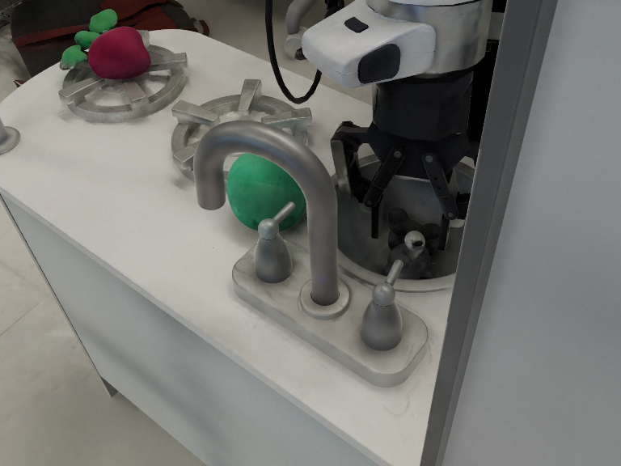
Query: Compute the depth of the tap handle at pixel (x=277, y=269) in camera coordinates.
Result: 0.481 metres.
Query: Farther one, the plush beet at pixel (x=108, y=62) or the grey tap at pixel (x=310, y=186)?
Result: The plush beet.
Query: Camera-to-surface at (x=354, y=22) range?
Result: 0.437 metres.
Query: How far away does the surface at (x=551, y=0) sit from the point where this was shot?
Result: 0.166 metres.
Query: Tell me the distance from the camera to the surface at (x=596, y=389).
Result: 0.256 metres.
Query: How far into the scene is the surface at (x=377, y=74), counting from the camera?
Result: 0.427 metres.
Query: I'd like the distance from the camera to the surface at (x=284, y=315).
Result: 0.471 metres.
